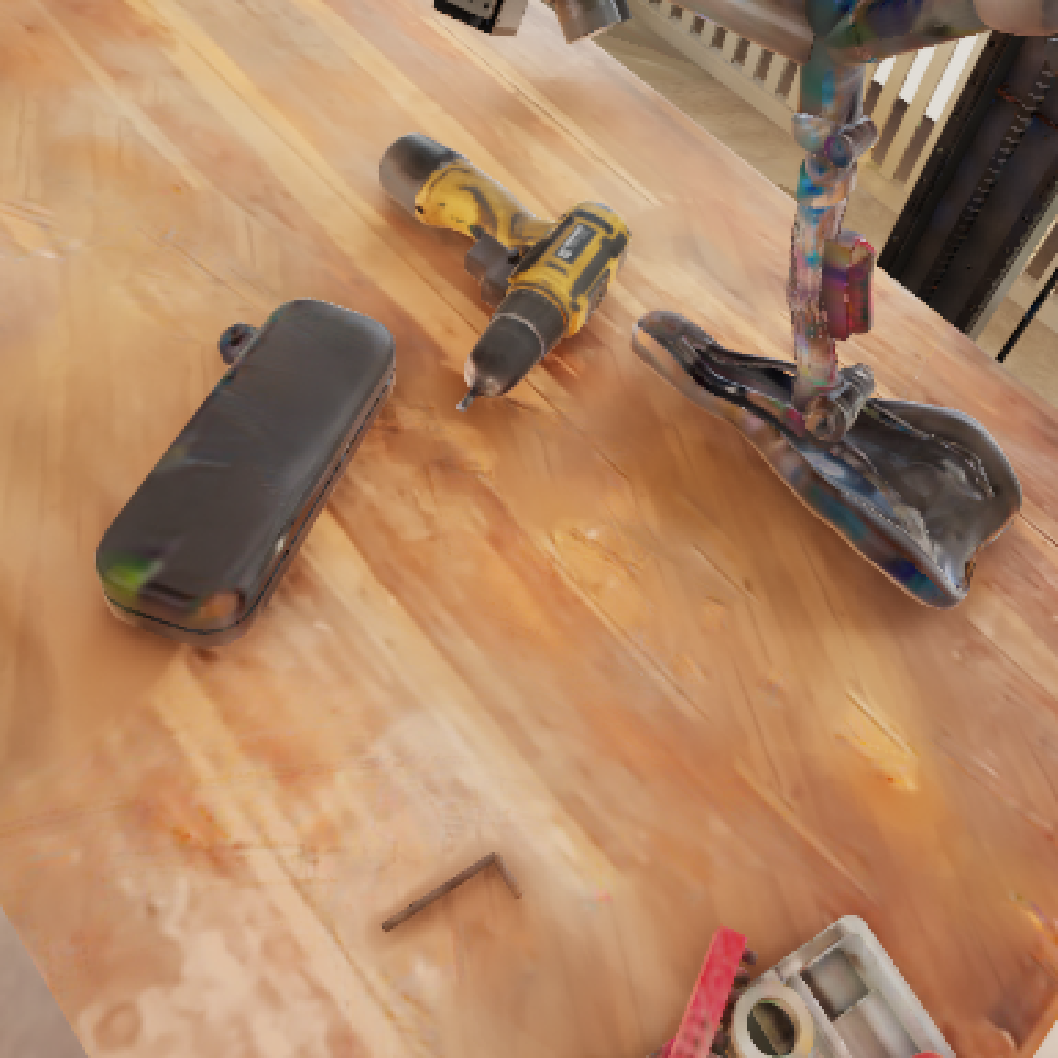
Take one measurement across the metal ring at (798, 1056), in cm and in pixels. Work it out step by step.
True size ≈ 3.7 cm
Edge pixels: (728, 1033), (815, 1033)
Size in pixels = 815 − 728 = 87 px
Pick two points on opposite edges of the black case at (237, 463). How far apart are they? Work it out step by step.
True size ≈ 8.5 cm
Edge pixels: (181, 430), (321, 512)
Size in pixels = √((321 − 181)² + (512 − 430)²) = 162 px
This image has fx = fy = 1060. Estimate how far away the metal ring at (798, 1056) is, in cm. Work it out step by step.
Depth = focal length × true size / size in pixels = 1060 × 3.7 / 87 = 45.1 cm
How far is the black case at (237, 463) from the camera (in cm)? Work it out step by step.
Depth = focal length × true size / size in pixels = 1060 × 8.5 / 162 = 55.6 cm
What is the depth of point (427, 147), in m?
0.757
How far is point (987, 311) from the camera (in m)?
1.154
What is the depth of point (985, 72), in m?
1.027
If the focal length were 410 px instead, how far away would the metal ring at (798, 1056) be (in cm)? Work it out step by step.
Depth = focal length × true size / size in pixels = 410 × 3.7 / 87 = 17.4 cm
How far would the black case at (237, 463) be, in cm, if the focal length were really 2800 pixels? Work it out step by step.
Depth = focal length × true size / size in pixels = 2800 × 8.5 / 162 = 146.9 cm
